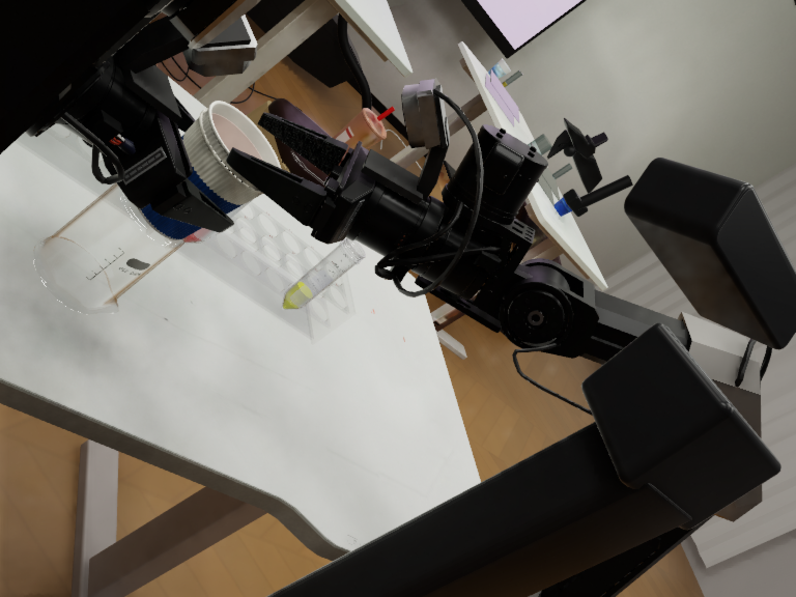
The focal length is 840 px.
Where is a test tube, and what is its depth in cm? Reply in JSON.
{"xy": [334, 264], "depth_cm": 92.1}
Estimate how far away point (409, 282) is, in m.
1.388
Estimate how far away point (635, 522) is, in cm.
40.9
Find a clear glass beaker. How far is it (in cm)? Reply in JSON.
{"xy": [115, 253], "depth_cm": 64.7}
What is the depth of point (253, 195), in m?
0.636
